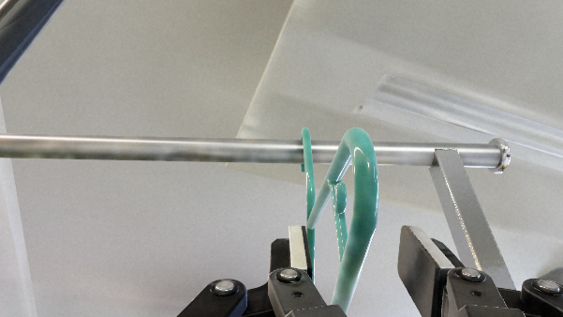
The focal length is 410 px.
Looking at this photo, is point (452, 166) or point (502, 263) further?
point (452, 166)

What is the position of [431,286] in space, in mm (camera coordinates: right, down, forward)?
(47, 40, 129)

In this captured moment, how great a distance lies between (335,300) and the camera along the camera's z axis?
0.188 m

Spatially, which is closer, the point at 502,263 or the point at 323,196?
the point at 323,196

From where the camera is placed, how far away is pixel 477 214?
0.370 m

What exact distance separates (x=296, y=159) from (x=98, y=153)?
19.8 cm

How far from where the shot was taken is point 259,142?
0.416 m

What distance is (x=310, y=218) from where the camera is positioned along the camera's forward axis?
1.055ft

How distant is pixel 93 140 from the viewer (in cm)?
40.6

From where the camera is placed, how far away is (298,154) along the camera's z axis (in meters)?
0.415

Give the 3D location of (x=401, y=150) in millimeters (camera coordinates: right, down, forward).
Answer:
(123, -8, 421)

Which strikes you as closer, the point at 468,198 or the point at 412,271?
the point at 412,271

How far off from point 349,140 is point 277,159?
10.63 inches

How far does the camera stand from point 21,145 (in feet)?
1.313

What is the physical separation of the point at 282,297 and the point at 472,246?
29.2cm

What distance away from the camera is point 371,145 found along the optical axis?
14.3cm

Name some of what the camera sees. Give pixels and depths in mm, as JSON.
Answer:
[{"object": "green clothes hanger", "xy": [362, 219], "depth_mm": 139}]

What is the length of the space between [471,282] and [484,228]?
10.87 inches
